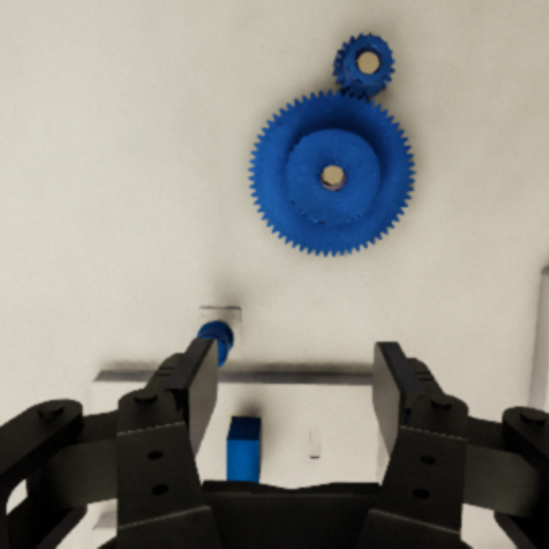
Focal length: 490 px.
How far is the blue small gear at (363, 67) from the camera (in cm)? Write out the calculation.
Actual size ≈ 2.1 cm
Edge pixels: (355, 92), (374, 35)
Size in pixels = sqrt((374 - 355)^2 + (92 - 35)^2) = 60 px
Distance from the camera = focal length * actual size / size in pixels = 490 * 2.1 / 60 = 17.1 cm
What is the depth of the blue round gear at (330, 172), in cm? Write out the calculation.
Actual size ≈ 6.1 cm
Edge pixels: (251, 189), (412, 156)
Size in pixels = sqrt((412 - 251)^2 + (189 - 156)^2) = 164 px
Distance from the camera = focal length * actual size / size in pixels = 490 * 6.1 / 164 = 18.2 cm
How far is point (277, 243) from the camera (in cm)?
19.6
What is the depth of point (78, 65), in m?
0.184
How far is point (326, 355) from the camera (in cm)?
20.3
